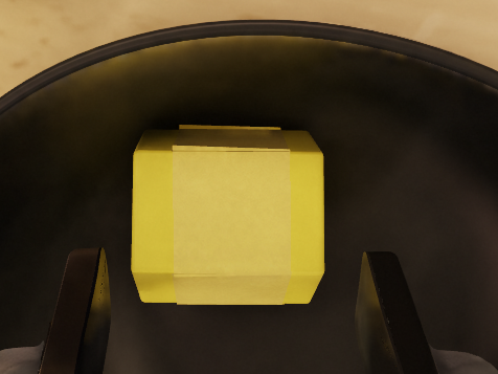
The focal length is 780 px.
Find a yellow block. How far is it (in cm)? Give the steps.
Location: (249, 214)
Edges: (132, 214), (324, 214)
Size in the image = 324 - 132 = 192 px
Actual size ≈ 3.9 cm
Distance = focal length × actual size / size in the image = 780 × 3.9 / 192 = 15.8 cm
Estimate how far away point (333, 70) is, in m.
0.166
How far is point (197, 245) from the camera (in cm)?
15.8
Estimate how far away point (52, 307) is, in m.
0.207
